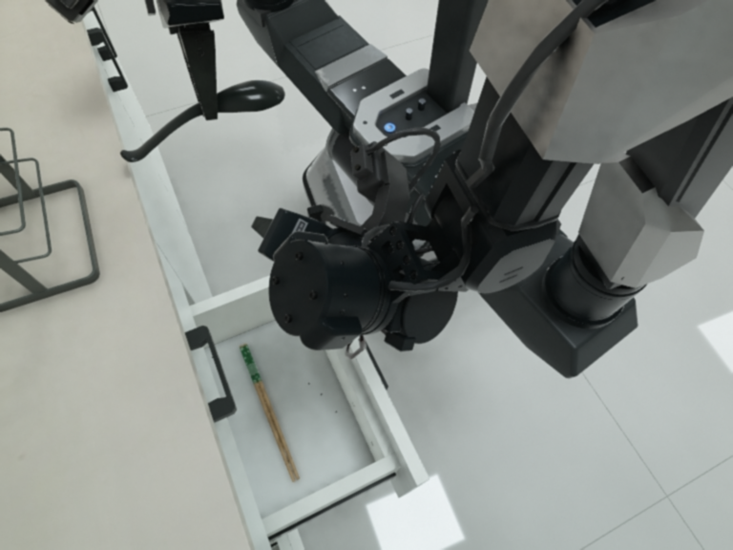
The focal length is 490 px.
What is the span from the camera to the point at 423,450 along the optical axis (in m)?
1.125

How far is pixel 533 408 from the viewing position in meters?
1.181

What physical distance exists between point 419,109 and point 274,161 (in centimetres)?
88.1

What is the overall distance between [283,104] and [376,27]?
1.707 ft

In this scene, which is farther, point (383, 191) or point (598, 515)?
point (598, 515)

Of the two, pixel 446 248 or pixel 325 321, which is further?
pixel 446 248

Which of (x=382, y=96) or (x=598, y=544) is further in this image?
(x=598, y=544)

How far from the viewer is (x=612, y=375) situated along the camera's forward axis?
1.227 metres

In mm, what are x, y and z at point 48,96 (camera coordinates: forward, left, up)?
(510, 332, 186)

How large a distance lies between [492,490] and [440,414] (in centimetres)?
19.6

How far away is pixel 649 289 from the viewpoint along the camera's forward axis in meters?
1.348

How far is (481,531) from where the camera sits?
1051mm

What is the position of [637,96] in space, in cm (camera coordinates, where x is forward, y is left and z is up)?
(17.0, -9.4, 6.2)

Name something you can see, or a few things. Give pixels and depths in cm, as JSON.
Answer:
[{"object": "dark grey dish rack", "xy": [6, 168], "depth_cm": 41.1}, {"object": "black spoon", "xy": [264, 97], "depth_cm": 45.1}, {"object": "wooden chopsticks", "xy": [251, 371], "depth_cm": 78.4}]

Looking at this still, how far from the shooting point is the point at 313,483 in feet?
2.357

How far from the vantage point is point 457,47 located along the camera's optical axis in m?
0.612

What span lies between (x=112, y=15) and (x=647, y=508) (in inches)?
89.02

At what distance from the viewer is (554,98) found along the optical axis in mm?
179
